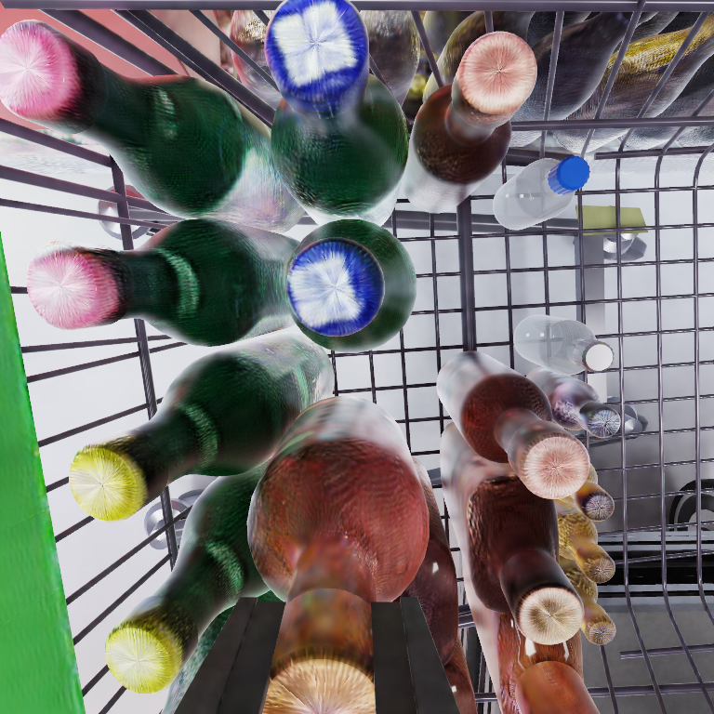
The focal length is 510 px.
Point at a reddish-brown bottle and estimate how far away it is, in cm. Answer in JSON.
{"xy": [333, 535], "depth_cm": 16.2}
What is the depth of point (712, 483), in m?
0.763
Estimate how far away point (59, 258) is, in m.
0.162
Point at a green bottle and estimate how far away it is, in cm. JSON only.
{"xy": [265, 387], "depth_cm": 24.7}
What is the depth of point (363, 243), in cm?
20.4
